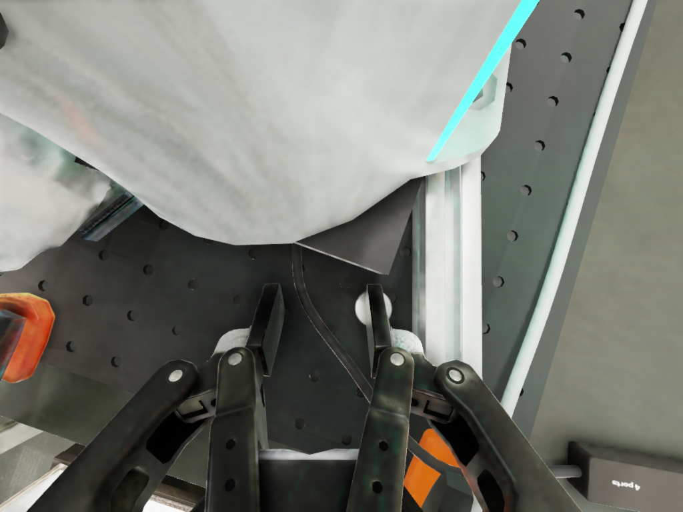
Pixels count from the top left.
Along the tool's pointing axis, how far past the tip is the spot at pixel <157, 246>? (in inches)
~0.9 inches

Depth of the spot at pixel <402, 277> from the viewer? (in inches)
~6.1 inches

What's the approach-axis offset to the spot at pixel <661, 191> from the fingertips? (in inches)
~1.9 inches

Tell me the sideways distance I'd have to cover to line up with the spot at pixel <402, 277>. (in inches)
1.6 inches to the right

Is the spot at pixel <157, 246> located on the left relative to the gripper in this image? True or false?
true

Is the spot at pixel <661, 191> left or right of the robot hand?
right

